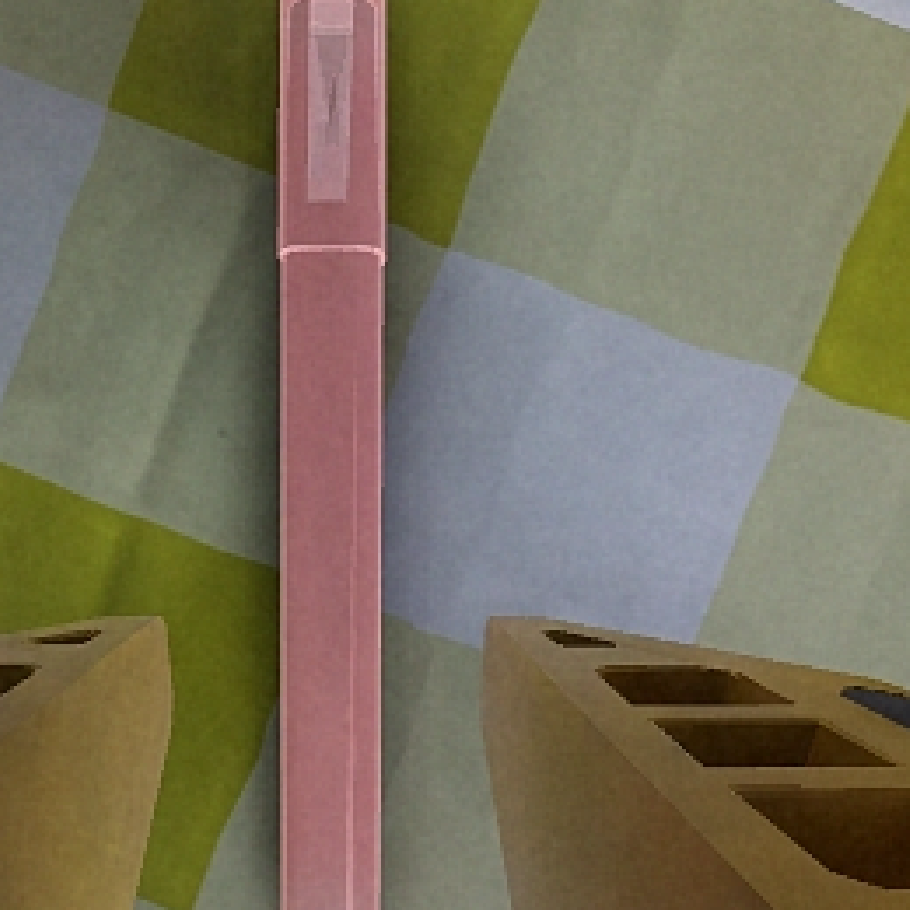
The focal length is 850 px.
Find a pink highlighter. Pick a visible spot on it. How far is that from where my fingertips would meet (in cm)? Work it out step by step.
Where the fingertips would meet: at (321, 661), depth: about 9.2 cm
Pink highlighter: at (327, 365), depth: about 11.3 cm
Ahead = object depth - fingertip depth = 11.3 - 9.2 = 2.1 cm
Right of the fingertips: about 0.0 cm
Down from the fingertips: about -3.5 cm
Distance = sqrt(ahead^2 + right^2 + down^2) = sqrt(2.1^2 + 0.0^2 + (-3.5)^2) = 4.1 cm
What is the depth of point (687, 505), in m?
0.126
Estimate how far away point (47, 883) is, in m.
0.060
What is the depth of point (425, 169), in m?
0.126
